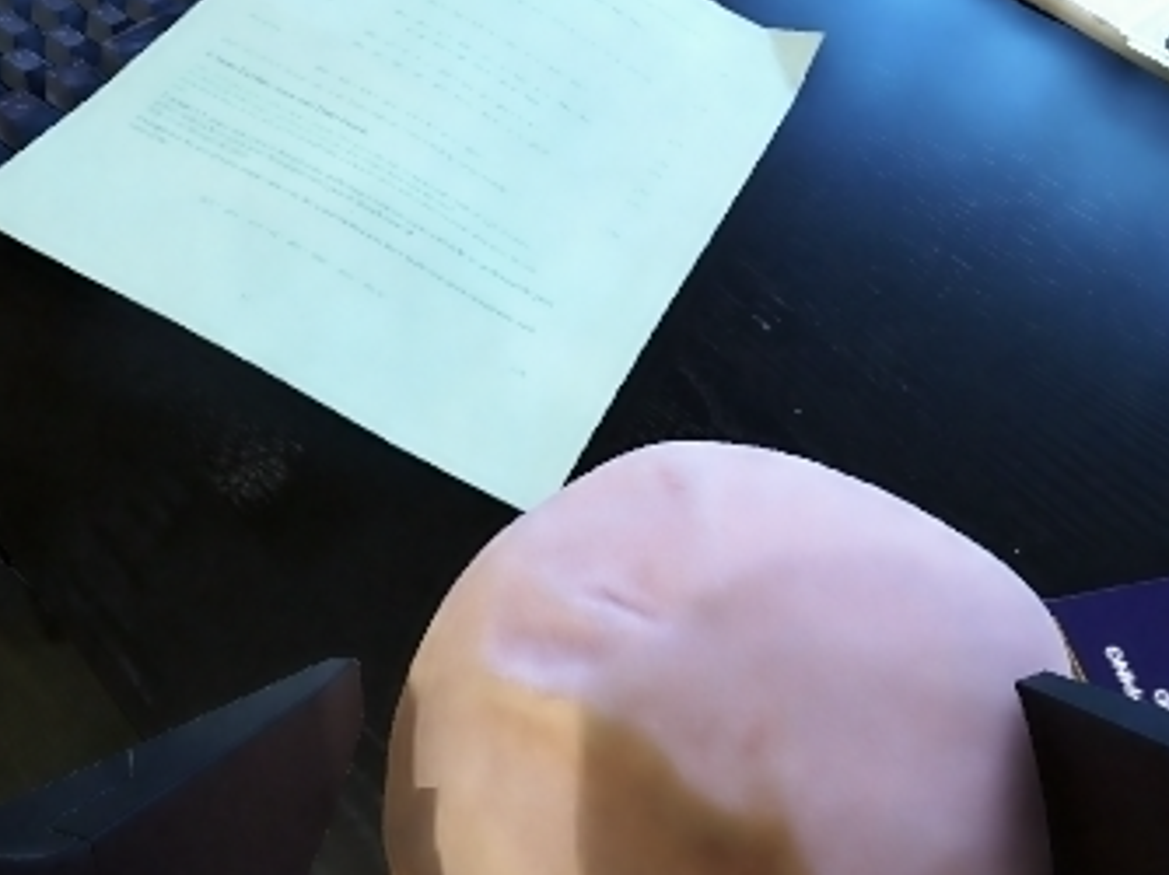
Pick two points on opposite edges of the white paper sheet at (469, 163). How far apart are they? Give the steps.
Actual span ≈ 22.5 cm
Endpoints: (189, 12), (682, 279)
Apparent span = √((682 - 189)² + (279 - 12)²) = 561 px
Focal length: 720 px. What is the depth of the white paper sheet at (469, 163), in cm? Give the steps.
Distance = focal length · actual span / apparent span = 720 · 22.5 / 561 = 28.9 cm
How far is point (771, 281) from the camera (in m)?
0.28
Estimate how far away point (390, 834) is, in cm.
10.9
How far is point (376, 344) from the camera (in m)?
0.24
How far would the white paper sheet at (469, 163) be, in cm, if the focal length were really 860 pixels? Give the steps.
Distance = focal length · actual span / apparent span = 860 · 22.5 / 561 = 34.5 cm
